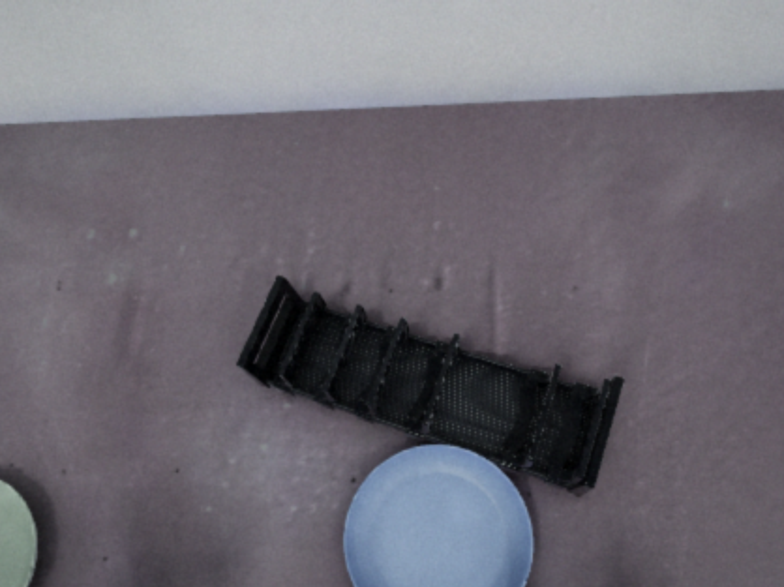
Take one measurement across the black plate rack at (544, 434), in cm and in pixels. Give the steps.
True size ≈ 39.7 cm
Edge pixels: (251, 332), (607, 438)
Size in pixels = sqrt((607 - 251)^2 + (438 - 332)^2) = 371 px
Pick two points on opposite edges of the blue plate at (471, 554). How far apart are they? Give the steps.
True size ≈ 19.9 cm
Edge pixels: (343, 542), (532, 542)
Size in pixels = 532 - 343 = 189 px
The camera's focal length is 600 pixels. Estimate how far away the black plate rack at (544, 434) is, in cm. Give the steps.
Distance from the camera = focal length * true size / size in pixels = 600 * 39.7 / 371 = 64.2 cm
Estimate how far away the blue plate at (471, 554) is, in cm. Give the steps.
Distance from the camera = focal length * true size / size in pixels = 600 * 19.9 / 189 = 63.2 cm
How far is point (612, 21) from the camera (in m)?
0.733
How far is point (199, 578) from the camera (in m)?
0.673
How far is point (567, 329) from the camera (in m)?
0.712
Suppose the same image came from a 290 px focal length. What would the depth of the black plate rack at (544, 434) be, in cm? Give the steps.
Distance from the camera = focal length * true size / size in pixels = 290 * 39.7 / 371 = 31.0 cm
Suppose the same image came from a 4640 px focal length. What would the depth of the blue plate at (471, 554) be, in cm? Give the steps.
Distance from the camera = focal length * true size / size in pixels = 4640 * 19.9 / 189 = 488.6 cm
